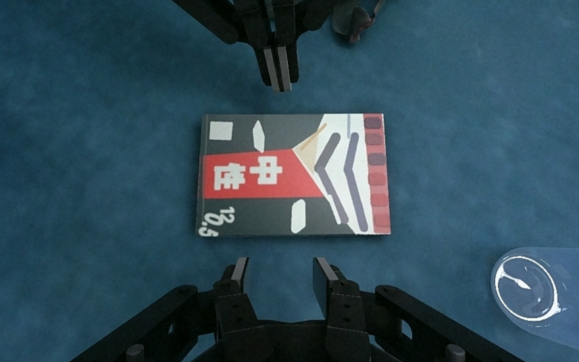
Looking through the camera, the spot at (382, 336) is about 0.122 meters away.
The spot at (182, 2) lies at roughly 0.145 meters from the camera.
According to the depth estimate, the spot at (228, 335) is 0.077 meters from the camera.
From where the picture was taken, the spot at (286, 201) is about 0.196 meters away.
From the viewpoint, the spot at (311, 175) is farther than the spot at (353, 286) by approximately 0.073 meters.
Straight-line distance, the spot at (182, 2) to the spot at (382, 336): 0.203 meters.
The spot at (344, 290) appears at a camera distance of 0.125 meters.
